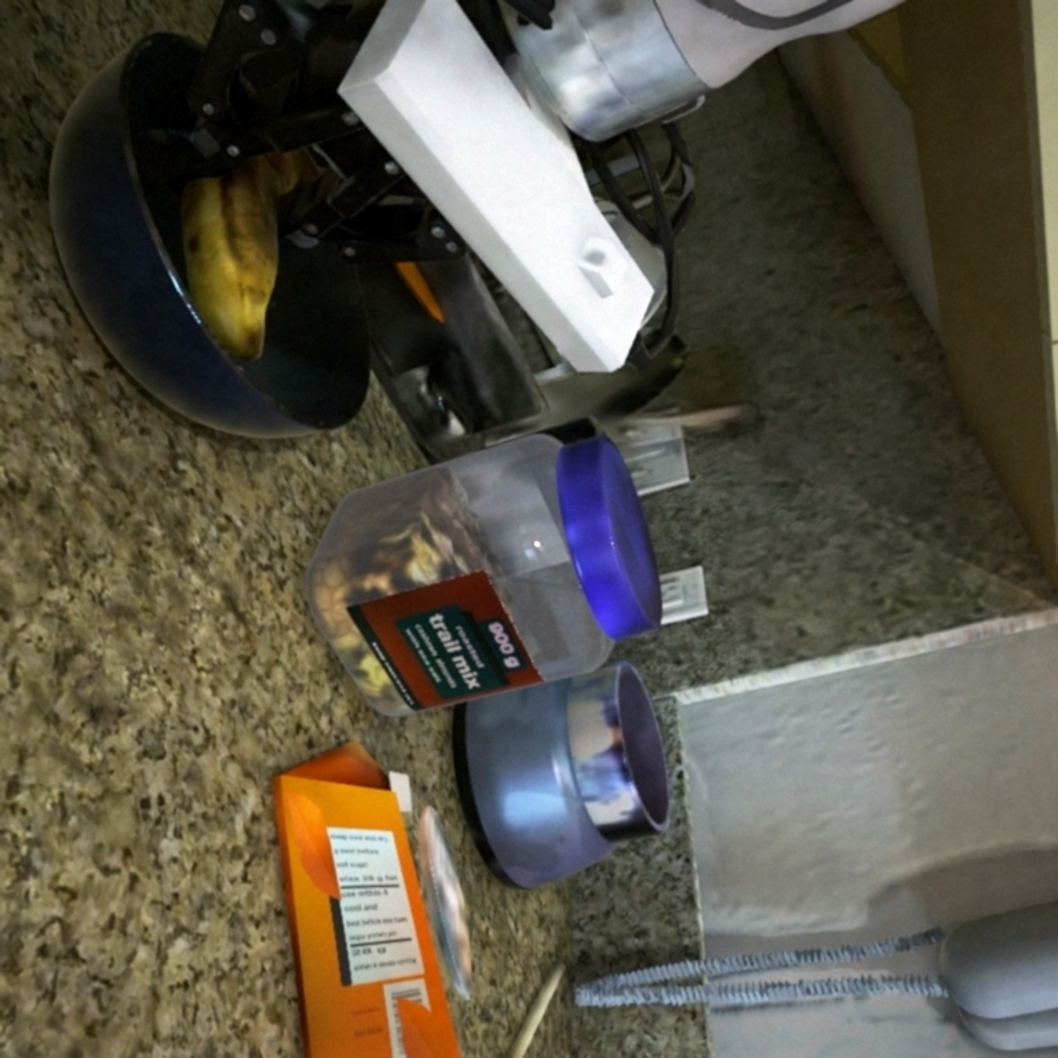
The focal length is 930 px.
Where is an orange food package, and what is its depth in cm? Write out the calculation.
Location: (347, 962)
Edge pixels: (288, 920), (421, 896)
Span in the image = √((421 − 288)² + (920 − 896)²) = 135 px
True span ≈ 6.3 cm
Depth = focal length × true span / span in the image = 930 × 6.3 / 135 = 43.4 cm
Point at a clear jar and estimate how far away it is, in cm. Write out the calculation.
Location: (482, 616)
Edge pixels: (314, 619), (569, 551)
Span in the image = √((569 − 314)² + (619 − 551)²) = 264 px
True span ≈ 14.5 cm
Depth = focal length × true span / span in the image = 930 × 14.5 / 264 = 51.1 cm
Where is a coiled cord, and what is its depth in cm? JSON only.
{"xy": [584, 995], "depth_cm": 67.7}
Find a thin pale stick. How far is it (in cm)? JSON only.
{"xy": [529, 1024], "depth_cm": 61.5}
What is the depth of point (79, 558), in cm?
36.1
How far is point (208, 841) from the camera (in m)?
0.387
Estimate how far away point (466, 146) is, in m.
0.264
